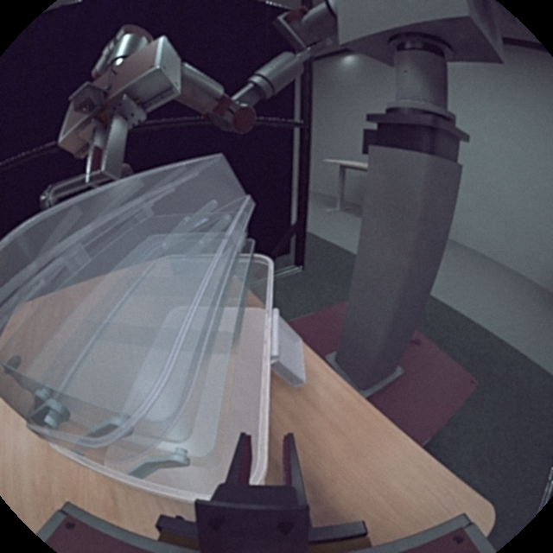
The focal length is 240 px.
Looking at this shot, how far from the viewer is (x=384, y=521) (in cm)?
12.7

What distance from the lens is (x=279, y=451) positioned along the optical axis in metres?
0.21

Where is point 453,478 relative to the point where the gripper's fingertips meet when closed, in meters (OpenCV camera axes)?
(0.196, 0.111, 0.021)

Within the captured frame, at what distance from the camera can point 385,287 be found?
430 millimetres

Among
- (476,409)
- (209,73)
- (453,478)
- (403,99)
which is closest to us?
(453,478)

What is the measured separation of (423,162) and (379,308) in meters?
0.29

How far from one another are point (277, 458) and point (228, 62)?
1748mm

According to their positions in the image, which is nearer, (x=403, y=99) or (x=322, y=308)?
(x=403, y=99)

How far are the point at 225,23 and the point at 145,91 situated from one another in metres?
1.58

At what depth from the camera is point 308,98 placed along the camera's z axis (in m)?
1.18

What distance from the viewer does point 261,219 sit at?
1.72m

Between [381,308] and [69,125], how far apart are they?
57.9cm

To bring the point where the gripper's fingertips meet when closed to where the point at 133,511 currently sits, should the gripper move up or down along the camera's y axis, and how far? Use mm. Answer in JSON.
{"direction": "down", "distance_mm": 122}

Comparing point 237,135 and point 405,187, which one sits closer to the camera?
point 405,187

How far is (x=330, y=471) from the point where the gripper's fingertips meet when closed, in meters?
0.12

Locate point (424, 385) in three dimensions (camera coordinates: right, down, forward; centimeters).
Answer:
(42.7, 31.5, 56.2)

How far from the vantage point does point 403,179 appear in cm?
33.5

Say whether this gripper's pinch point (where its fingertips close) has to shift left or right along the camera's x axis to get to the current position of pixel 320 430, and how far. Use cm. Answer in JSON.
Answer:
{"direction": "right", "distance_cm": 5.4}

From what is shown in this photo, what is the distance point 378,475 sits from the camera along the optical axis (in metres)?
0.17

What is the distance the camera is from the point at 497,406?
691 millimetres

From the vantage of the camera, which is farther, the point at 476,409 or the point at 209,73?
the point at 209,73

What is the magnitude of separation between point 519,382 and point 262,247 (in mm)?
1974

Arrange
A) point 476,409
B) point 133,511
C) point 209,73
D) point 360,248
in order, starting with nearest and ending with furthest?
point 133,511
point 360,248
point 476,409
point 209,73

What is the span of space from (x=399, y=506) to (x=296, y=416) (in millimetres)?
157

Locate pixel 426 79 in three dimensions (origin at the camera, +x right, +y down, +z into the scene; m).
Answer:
(0.241, -0.316, 0.246)

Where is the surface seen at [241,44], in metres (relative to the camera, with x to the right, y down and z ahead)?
(-0.222, -1.475, 1.035)

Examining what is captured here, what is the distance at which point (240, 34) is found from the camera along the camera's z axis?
38.75 inches
